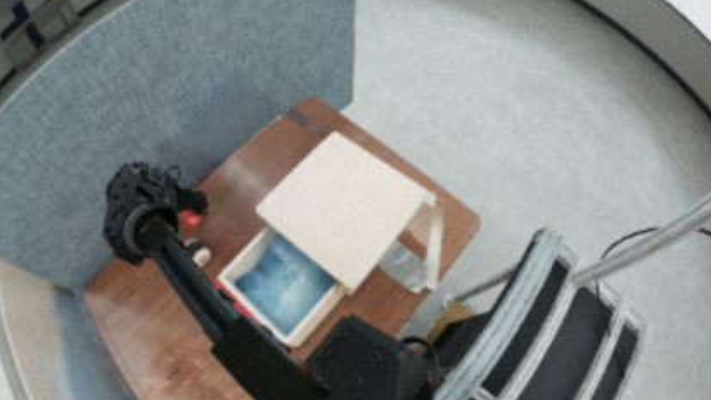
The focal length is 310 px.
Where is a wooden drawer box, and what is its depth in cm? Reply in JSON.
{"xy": [334, 222], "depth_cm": 35.3}
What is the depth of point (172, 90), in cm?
35.4
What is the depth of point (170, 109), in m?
0.371
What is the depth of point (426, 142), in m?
1.403
